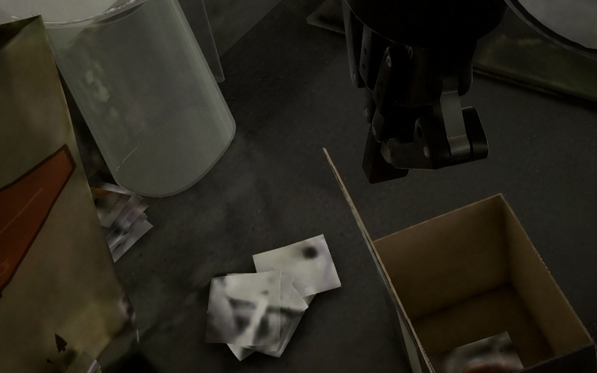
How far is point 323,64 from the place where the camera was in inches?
40.37

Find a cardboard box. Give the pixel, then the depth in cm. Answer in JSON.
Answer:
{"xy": [438, 296], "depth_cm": 79.1}

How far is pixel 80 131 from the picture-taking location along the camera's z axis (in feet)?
3.190

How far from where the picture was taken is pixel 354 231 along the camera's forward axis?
0.877m

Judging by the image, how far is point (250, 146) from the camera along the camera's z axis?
38.32 inches

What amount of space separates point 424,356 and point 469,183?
0.282m

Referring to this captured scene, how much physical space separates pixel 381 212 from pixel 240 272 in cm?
10.9

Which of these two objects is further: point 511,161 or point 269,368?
point 511,161

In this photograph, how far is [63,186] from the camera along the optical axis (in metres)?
0.689

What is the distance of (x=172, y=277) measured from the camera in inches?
35.00

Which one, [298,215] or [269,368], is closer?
[269,368]

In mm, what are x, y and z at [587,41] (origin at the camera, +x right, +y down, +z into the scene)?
(79, -40, 339)

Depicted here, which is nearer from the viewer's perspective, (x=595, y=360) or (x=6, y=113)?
(x=6, y=113)

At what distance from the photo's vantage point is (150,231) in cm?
93.1

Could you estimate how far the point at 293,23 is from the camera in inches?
42.43

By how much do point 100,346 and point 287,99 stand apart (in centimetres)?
30.3

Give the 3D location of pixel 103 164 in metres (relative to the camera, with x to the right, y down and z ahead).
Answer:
(-0.158, -0.018, 1.002)

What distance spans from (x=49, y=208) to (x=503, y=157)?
35.4 cm
